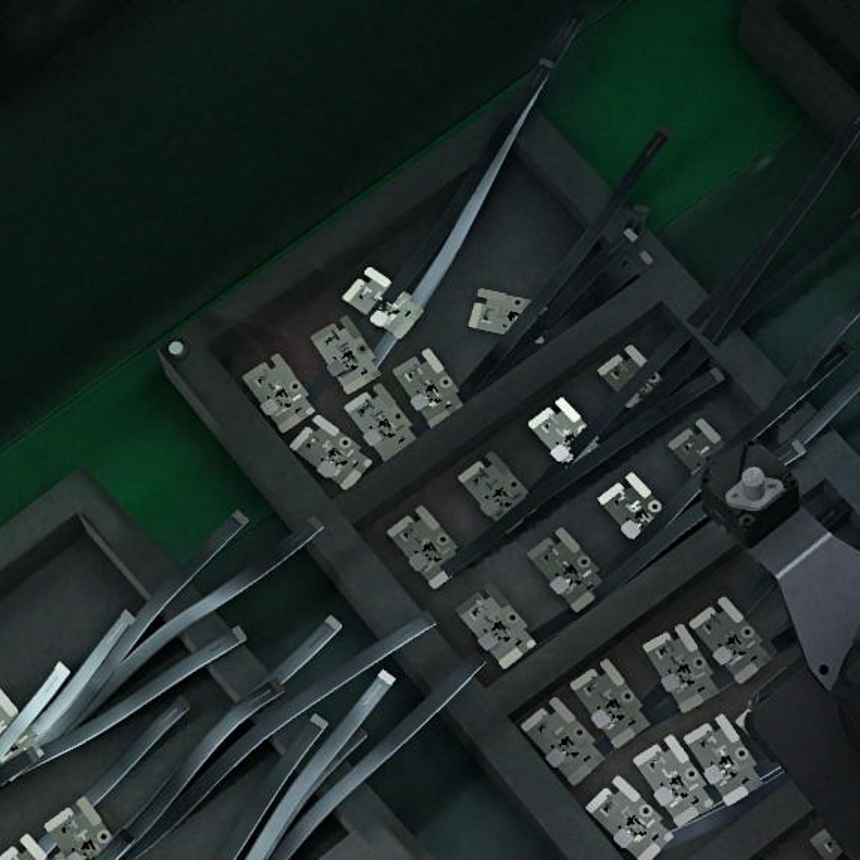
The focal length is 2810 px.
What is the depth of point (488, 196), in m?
1.364
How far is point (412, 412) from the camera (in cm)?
132.2
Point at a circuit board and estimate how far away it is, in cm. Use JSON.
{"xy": [703, 742], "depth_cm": 123.6}
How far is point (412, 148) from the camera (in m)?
1.402
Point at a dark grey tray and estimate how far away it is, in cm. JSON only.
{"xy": [509, 253], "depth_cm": 135.0}
